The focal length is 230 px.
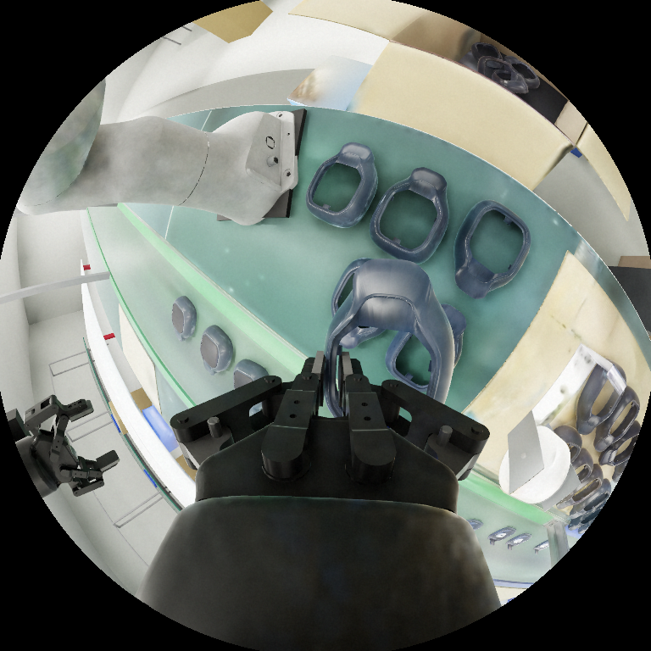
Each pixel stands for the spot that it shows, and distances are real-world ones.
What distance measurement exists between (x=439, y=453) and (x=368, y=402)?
3.5cm

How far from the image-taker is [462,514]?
1.023 ft

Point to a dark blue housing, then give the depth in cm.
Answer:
(407, 308), 11.7 cm

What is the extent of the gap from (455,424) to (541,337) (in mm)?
265

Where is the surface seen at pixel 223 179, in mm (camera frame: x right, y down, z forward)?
(-129, -185, 228)

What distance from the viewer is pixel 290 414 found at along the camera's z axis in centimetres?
7.7

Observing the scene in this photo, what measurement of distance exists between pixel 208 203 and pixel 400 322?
11.26 inches

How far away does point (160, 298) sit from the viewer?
0.582 meters

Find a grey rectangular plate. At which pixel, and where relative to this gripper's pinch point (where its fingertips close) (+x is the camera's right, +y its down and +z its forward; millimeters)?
(519,456), offset (248, 142, 33)

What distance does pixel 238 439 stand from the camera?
9.0 centimetres

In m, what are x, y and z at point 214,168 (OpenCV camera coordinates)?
(-0.134, -0.189, 0.206)

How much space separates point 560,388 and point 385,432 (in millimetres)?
348

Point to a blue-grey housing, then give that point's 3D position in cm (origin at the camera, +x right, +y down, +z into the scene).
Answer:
(180, 304), at (-35.1, -5.0, 47.8)

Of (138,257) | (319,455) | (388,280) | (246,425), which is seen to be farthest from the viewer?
(138,257)

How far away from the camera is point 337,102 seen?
480 mm

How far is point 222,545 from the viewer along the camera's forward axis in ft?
0.058

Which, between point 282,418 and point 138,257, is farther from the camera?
point 138,257

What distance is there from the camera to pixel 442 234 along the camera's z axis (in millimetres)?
228

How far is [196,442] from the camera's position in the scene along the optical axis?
0.232 ft

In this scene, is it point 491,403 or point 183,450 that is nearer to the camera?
point 183,450
